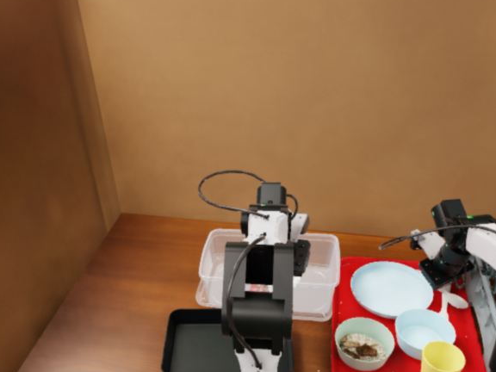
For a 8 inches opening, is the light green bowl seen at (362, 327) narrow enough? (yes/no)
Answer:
yes
